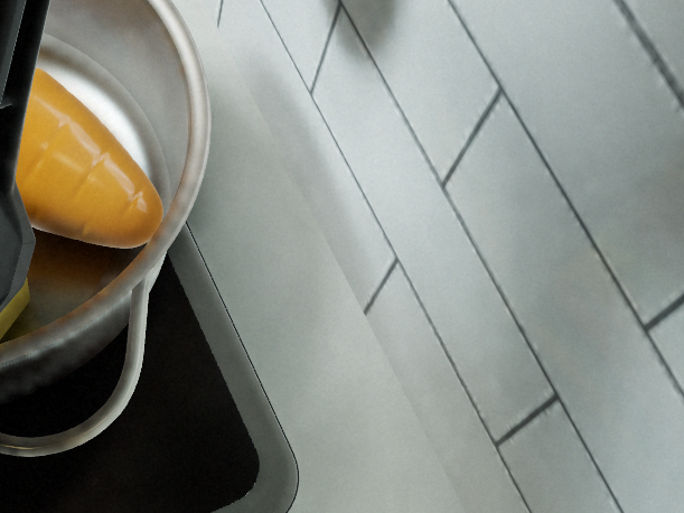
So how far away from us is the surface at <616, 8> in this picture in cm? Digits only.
15.3
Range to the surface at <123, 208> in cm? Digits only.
25.5
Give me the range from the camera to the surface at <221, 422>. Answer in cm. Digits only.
26.3
